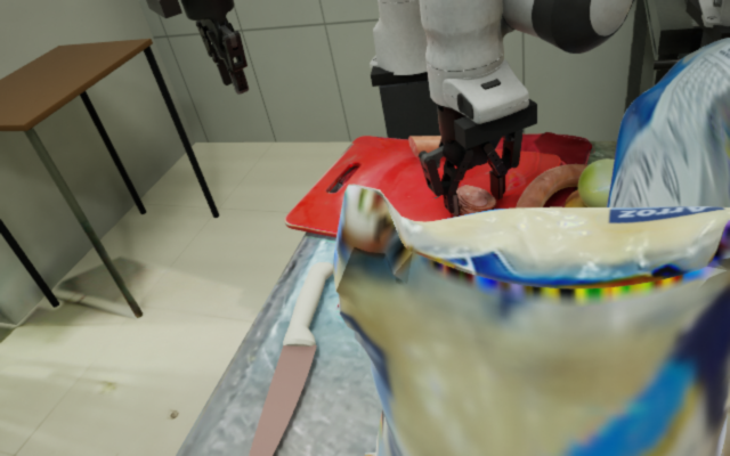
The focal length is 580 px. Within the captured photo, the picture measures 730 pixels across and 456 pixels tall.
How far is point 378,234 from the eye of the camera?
278mm

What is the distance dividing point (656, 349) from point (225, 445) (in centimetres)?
45.2

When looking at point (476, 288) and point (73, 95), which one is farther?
point (73, 95)

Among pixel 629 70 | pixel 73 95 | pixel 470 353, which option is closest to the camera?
pixel 470 353

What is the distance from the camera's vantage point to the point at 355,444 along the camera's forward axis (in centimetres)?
55.5

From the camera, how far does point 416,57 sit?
115.7 cm

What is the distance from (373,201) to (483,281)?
0.07 m

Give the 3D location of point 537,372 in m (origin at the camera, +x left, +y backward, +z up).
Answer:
(-0.082, -0.275, -0.069)

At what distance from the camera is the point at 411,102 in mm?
1210

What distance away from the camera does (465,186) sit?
2.610 feet

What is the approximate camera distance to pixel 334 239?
815 mm

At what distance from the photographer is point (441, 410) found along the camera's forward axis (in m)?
0.31

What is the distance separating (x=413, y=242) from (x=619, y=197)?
1.221 ft

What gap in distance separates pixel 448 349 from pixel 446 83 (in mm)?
413

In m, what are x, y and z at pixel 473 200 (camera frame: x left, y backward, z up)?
(-0.145, -0.768, 0.037)

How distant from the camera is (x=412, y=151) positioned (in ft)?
3.07

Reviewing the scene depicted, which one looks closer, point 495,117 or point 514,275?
point 514,275
